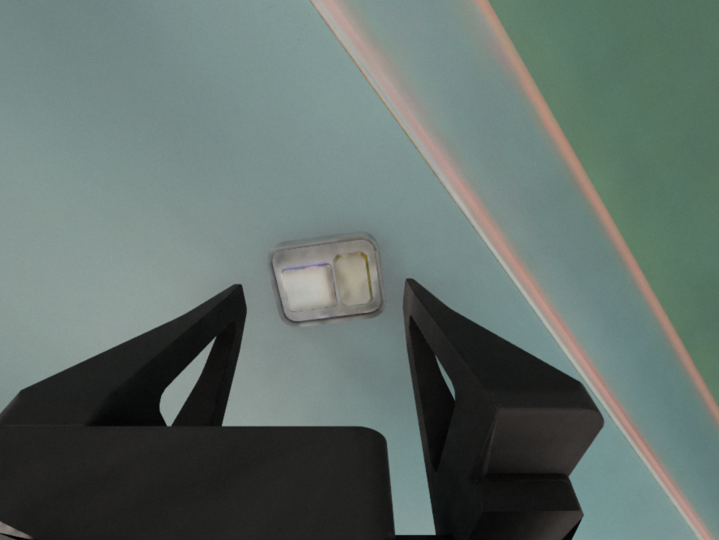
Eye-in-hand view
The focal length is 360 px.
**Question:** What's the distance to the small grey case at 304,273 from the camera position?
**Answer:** 0.138 meters

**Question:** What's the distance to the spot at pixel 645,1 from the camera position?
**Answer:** 0.113 meters

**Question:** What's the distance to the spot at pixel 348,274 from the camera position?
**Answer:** 0.139 meters

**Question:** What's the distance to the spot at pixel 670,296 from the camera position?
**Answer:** 0.159 meters

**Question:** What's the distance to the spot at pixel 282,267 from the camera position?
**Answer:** 0.139 meters

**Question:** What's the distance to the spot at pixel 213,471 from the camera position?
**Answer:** 0.058 meters

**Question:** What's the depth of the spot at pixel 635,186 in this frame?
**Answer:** 0.138 meters

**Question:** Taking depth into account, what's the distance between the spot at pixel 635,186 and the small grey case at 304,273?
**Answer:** 0.131 meters

